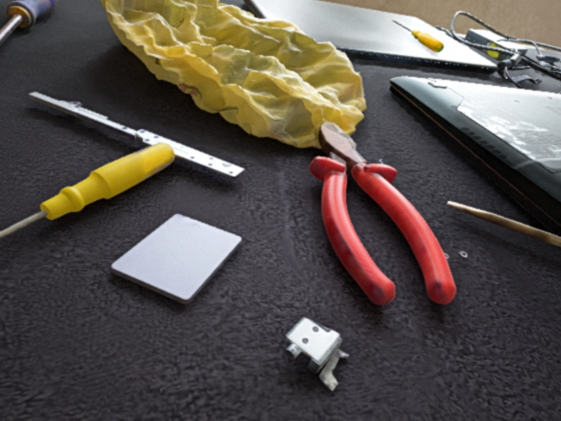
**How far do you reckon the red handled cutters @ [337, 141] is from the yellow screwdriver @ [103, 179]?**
15.0 cm

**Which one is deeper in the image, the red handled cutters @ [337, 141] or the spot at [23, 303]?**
the red handled cutters @ [337, 141]

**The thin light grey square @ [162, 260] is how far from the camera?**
15.2 cm

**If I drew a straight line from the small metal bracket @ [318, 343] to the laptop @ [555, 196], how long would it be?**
19.5 cm

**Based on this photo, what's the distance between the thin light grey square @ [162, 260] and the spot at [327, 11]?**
54.6 cm

